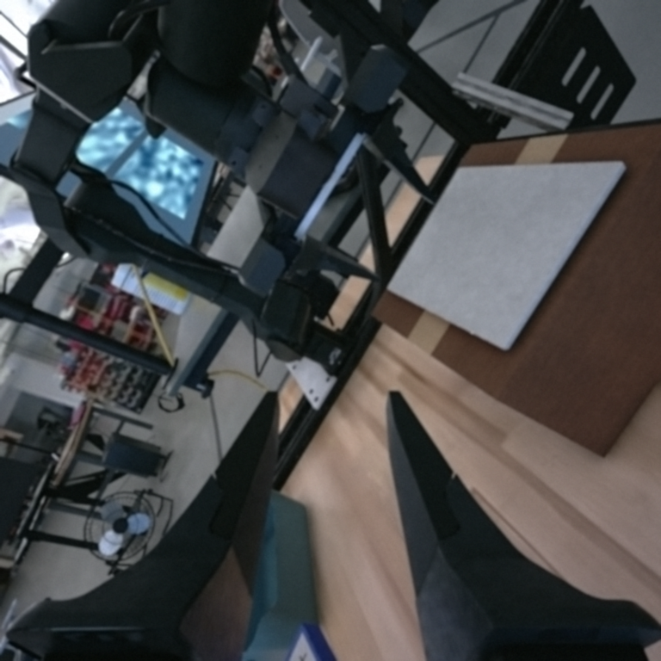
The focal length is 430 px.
Which is at less depth: the white rectangular panel at pixel (x=464, y=257) or the spot at (x=369, y=321)?
The white rectangular panel at pixel (x=464, y=257)
Work out how far the spot at (x=369, y=453) is from the camera's viewpoint. Answer in metres. A rough figure will do.
0.54 metres
The spot at (x=443, y=384) vs the spot at (x=188, y=61): is the first one farther from the camera?
Yep
